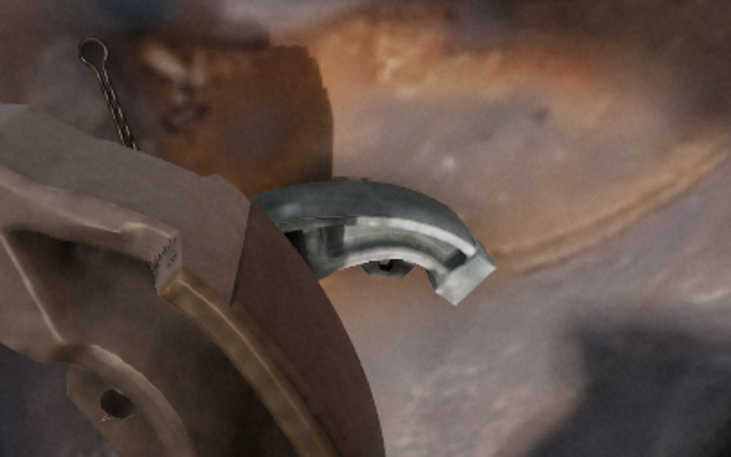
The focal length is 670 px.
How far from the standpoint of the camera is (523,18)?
0.183m

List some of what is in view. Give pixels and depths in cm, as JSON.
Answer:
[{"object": "grey brake shoe", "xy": [461, 265], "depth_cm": 18.6}]

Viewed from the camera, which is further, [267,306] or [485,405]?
[485,405]

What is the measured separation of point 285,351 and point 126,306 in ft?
0.055

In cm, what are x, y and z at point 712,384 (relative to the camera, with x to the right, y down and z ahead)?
(11.5, 5.3, 23.8)

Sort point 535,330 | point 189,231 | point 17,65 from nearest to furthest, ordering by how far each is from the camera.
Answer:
point 189,231 < point 17,65 < point 535,330

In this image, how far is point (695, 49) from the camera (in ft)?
0.628

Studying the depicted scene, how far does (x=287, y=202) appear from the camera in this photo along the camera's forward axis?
0.181 meters

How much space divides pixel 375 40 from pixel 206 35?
0.145ft

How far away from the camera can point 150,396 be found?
0.059m

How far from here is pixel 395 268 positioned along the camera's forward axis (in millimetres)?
191

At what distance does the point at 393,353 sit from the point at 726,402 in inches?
4.62

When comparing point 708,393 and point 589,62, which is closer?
point 589,62

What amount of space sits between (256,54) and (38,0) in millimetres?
57

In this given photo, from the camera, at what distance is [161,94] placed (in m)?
0.179

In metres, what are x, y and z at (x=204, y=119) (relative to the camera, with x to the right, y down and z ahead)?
(-0.045, -0.030, 0.183)

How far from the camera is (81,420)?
0.219 meters

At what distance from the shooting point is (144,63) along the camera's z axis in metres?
0.176
